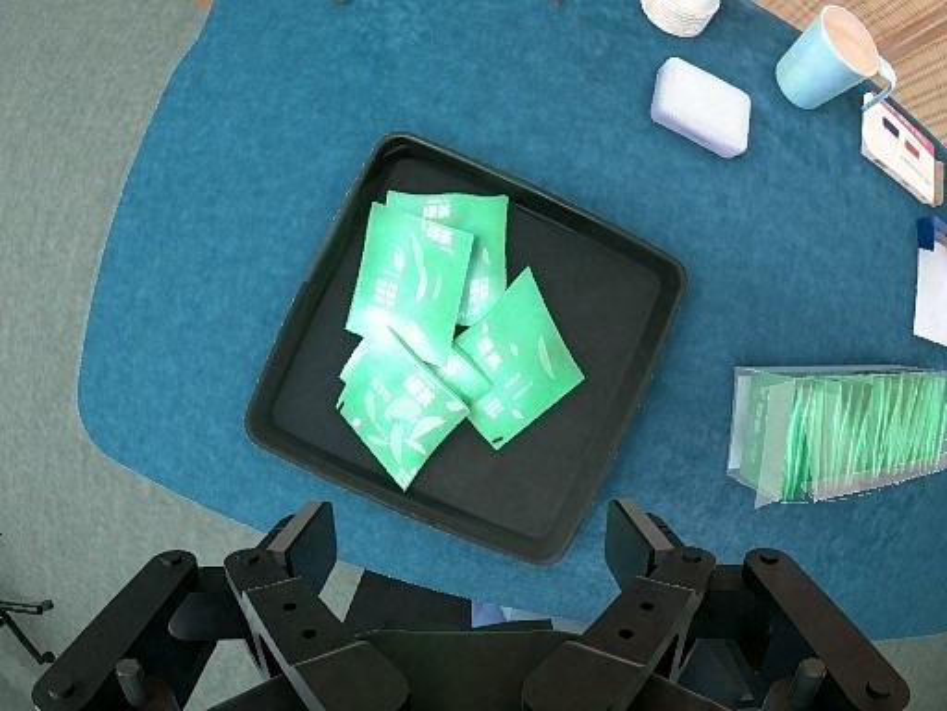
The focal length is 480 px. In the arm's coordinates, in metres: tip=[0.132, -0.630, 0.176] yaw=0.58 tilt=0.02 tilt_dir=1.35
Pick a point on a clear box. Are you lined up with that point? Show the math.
Clear box: at (864, 434)
Going straight down, the gripper lands at: (467, 402)
Offset right in the image ≈ 0.313 m
Offset up in the image ≈ -0.021 m
Image right, in the arm's axes = (cos(yaw), sin(yaw)) = (cos(0.58), sin(0.58)) = (0.836, 0.548)
Image up, in the arm's axes = (-sin(yaw), cos(yaw)) = (-0.548, 0.836)
Move = offset right · image right + offset up · image up = 0.313 · (0.836, 0.548) + (-0.021) · (-0.548, 0.836) = (0.273, 0.154) m
New position = tip + move = (0.132, -0.630) + (0.273, 0.154) = (0.405, -0.476) m
Length of the move = √(0.273² + 0.154²) = 0.313 m
Lined up (within 0.02 m)? 0.313 ≥ 0.02, so no
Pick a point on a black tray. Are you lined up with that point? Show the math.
Black tray: at (505, 508)
Going straight down, the gripper lands at: (467, 402)
Offset right in the image ≈ 0.032 m
Offset up in the image ≈ -0.095 m
Image right, in the arm's axes = (cos(yaw), sin(yaw)) = (cos(0.58), sin(0.58)) = (0.836, 0.548)
Image up, in the arm's axes = (-sin(yaw), cos(yaw)) = (-0.548, 0.836)
Move = offset right · image right + offset up · image up = 0.032 · (0.836, 0.548) + (-0.095) · (-0.548, 0.836) = (0.079, -0.062) m
New position = tip + move = (0.132, -0.630) + (0.079, -0.062) = (0.211, -0.692) m
Length of the move = √(0.079² + (-0.062)²) = 0.100 m
Lined up (within 0.02 m)? 0.100 ≥ 0.02, so no
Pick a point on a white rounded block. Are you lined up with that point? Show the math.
White rounded block: at (685, 99)
Going straight down, the gripper lands at: (467, 402)
Offset right in the image ≈ 0.190 m
Offset up in the image ≈ 0.259 m
Image right, in the arm's axes = (cos(yaw), sin(yaw)) = (cos(0.58), sin(0.58)) = (0.836, 0.548)
Image up, in the arm's axes = (-sin(yaw), cos(yaw)) = (-0.548, 0.836)
Move = offset right · image right + offset up · image up = 0.190 · (0.836, 0.548) + 0.259 · (-0.548, 0.836) = (0.017, 0.321) m
New position = tip + move = (0.132, -0.630) + (0.017, 0.321) = (0.149, -0.309) m
Length of the move = √(0.017² + 0.321²) = 0.321 m
Lined up (within 0.02 m)? 0.321 ≥ 0.02, so no
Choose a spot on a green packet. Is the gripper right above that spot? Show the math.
Green packet: at (413, 424)
Going straight down, the gripper lands at: (467, 402)
Offset right in the image ≈ -0.043 m
Offset up in the image ≈ -0.016 m
Image right, in the arm's axes = (cos(yaw), sin(yaw)) = (cos(0.58), sin(0.58)) = (0.836, 0.548)
Image up, in the arm's axes = (-sin(yaw), cos(yaw)) = (-0.548, 0.836)
Move = offset right · image right + offset up · image up = -0.043 · (0.836, 0.548) + (-0.016) · (-0.548, 0.836) = (-0.027, -0.037) m
New position = tip + move = (0.132, -0.630) + (-0.027, -0.037) = (0.105, -0.667) m
Length of the move = √((-0.027)² + (-0.037)²) = 0.046 m
Lined up (within 0.02 m)? 0.046 ≥ 0.02, so no
